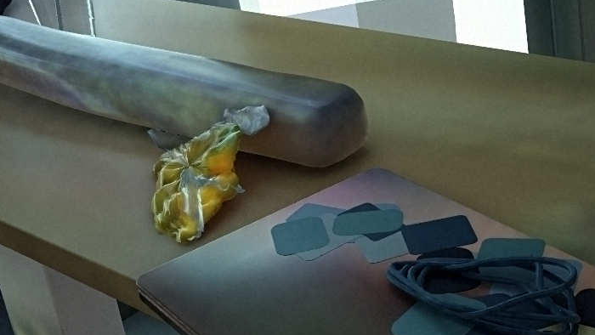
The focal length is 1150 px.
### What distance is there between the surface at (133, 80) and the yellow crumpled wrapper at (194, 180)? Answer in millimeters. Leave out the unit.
192

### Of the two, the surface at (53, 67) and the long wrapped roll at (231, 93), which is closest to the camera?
long wrapped roll at (231, 93)

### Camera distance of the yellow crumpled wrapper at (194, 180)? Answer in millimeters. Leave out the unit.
886

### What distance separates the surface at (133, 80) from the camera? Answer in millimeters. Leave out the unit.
1042

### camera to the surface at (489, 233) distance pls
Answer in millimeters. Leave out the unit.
778

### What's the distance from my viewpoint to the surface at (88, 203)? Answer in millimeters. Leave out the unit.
963

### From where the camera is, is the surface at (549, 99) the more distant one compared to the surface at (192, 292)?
yes

